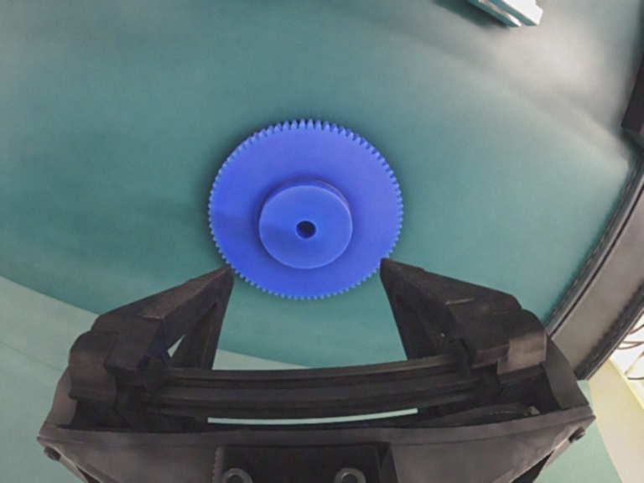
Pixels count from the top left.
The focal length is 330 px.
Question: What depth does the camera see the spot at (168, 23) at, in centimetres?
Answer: The spot at (168, 23) sits about 15.0 cm away.

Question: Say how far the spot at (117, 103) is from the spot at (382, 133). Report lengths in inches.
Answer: 6.7 in or so.

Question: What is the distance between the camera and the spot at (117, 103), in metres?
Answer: Around 0.170 m.

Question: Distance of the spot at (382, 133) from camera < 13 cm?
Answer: No

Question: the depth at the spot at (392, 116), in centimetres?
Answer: Roughly 18.7 cm.

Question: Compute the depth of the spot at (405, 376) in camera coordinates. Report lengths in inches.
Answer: 3.3 in, roughly.

